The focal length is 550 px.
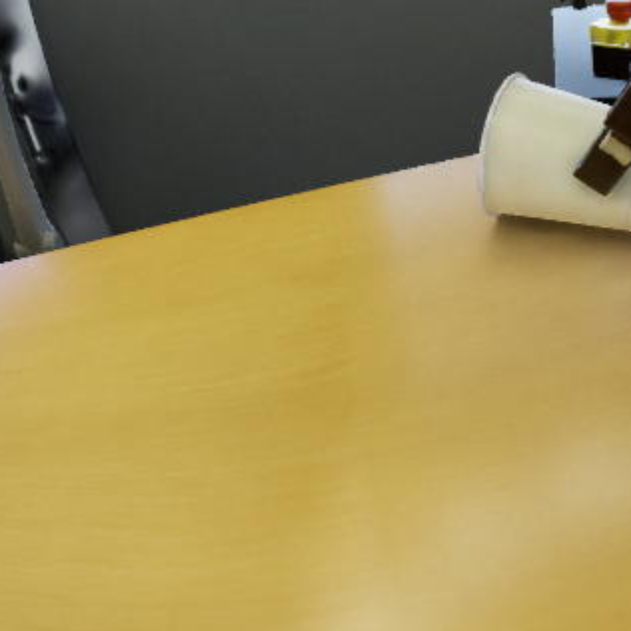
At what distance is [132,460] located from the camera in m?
0.248

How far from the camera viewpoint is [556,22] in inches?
34.18

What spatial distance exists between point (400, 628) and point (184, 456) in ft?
0.403

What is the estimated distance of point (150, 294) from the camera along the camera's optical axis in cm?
35.7

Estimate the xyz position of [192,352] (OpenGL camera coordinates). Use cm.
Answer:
(-6.8, -2.2, -30.0)

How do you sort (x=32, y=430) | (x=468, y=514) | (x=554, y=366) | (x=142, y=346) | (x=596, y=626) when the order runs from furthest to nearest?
1. (x=142, y=346)
2. (x=32, y=430)
3. (x=554, y=366)
4. (x=468, y=514)
5. (x=596, y=626)

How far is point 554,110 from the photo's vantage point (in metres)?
0.251

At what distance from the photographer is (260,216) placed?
1.324 ft

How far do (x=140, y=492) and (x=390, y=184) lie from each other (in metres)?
0.274

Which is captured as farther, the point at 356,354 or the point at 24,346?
the point at 24,346

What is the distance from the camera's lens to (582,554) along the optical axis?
0.158m

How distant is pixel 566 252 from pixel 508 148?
6.8cm

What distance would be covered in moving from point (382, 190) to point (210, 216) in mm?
138

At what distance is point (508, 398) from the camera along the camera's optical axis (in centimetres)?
21.9

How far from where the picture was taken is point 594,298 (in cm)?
24.5

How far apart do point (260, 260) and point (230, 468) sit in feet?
0.523

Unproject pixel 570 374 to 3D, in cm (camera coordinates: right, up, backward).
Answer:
(10.7, -2.9, -21.7)

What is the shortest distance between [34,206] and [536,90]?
0.461 meters

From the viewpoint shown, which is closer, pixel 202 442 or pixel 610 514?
pixel 610 514

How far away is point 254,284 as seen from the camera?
33.6cm

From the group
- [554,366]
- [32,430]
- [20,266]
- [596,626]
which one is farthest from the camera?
[20,266]

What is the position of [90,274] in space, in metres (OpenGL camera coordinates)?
(-0.174, 0.024, -0.400)

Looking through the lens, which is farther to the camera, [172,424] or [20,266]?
[20,266]
